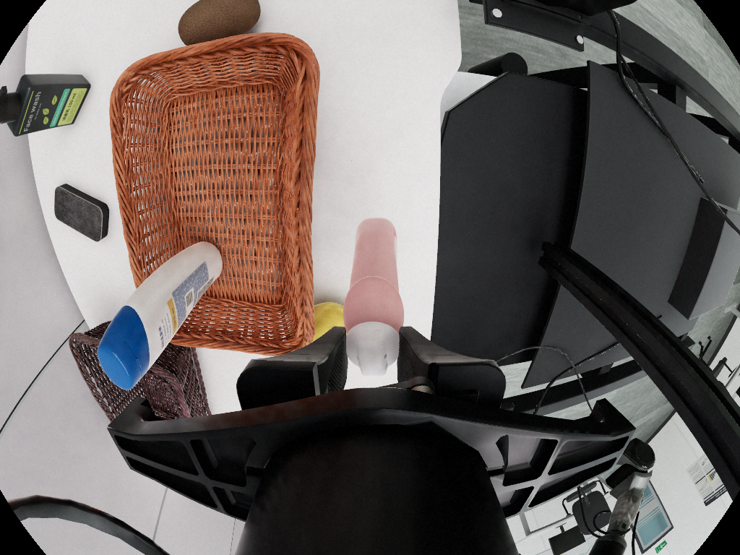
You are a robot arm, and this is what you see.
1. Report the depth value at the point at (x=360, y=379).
Approx. 415 millimetres
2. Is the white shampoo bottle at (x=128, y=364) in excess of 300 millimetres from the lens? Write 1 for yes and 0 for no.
0
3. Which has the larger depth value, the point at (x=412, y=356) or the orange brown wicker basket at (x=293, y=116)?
The orange brown wicker basket at (x=293, y=116)
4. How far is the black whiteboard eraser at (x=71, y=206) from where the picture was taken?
Approx. 234 millimetres
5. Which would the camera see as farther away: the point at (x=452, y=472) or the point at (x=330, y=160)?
The point at (x=330, y=160)
